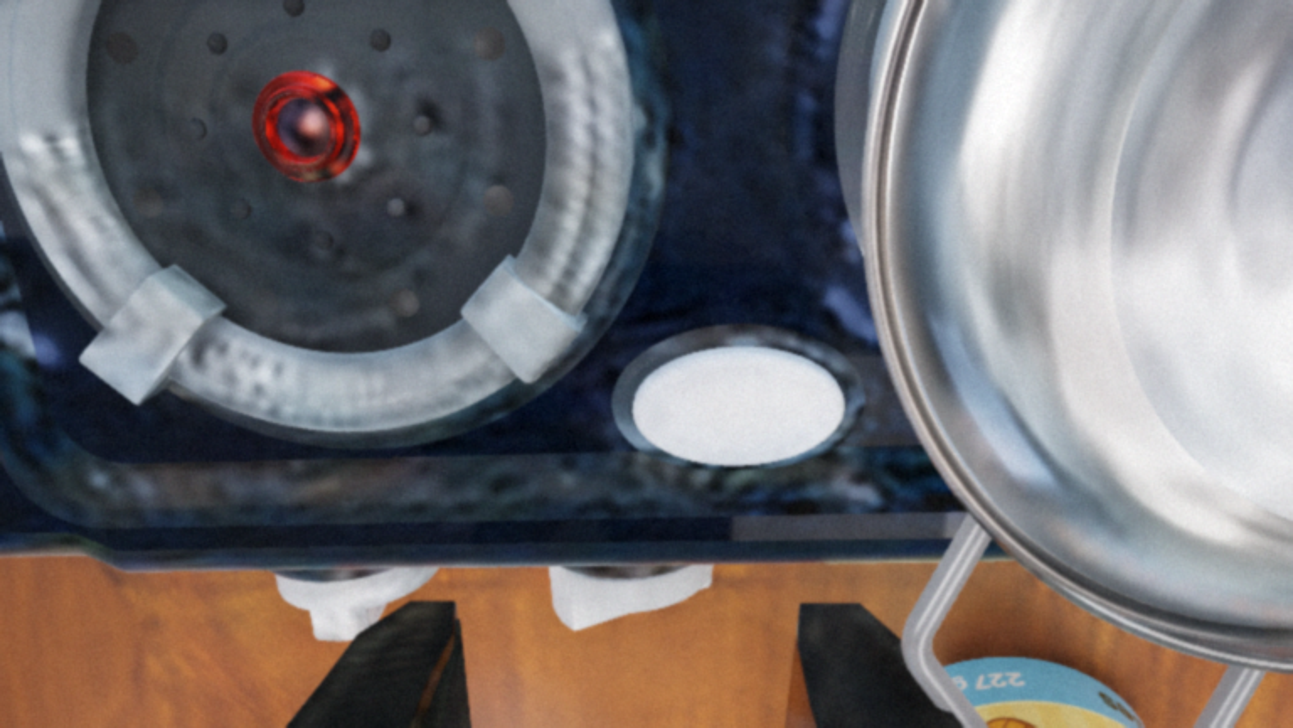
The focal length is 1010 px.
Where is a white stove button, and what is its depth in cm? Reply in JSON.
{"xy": [701, 415], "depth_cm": 13.8}
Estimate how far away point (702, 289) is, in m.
0.14
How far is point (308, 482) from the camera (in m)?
0.15
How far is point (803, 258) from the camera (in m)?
0.13
